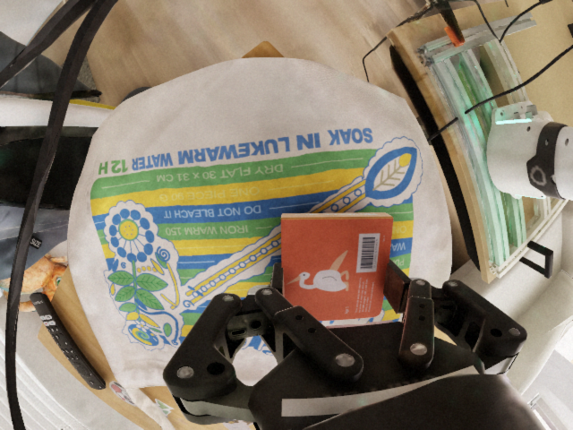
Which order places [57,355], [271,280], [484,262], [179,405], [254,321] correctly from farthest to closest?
[484,262], [57,355], [271,280], [254,321], [179,405]

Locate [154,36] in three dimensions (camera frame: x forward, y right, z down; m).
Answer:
(0.899, -0.674, -0.911)

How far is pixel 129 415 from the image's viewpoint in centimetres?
24.5

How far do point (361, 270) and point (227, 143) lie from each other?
0.387ft

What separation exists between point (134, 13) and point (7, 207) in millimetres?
1384

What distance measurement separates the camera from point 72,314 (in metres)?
0.19

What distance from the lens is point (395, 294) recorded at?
13.2 cm

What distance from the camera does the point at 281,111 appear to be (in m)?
0.15

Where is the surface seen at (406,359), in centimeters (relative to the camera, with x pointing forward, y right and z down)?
(6.2, 3.8, 4.6)

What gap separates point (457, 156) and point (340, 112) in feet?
1.18

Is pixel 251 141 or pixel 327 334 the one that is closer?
pixel 327 334

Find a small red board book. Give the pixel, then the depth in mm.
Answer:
(317, 253), 146 mm

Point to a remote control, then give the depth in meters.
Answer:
(55, 319), 0.183 meters

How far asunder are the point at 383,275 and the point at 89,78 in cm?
161.0

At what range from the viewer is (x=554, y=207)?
0.36 m

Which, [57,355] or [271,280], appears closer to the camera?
[271,280]

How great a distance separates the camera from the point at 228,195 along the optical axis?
161mm

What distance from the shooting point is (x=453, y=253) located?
124.1 centimetres

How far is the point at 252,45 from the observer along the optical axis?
947 millimetres
